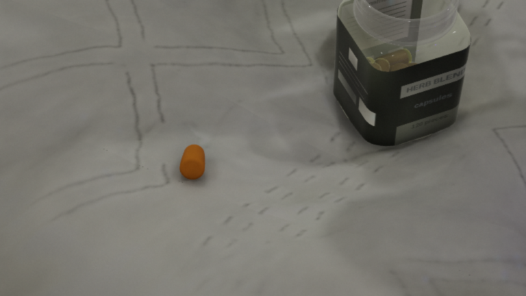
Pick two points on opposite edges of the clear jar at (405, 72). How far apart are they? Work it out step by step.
True span ≈ 9.0 cm
Edges: (334, 72), (465, 72)
Apparent span = 465 − 334 = 131 px
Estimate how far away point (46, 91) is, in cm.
69.5
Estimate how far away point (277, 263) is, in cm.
57.9
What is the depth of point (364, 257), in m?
0.57
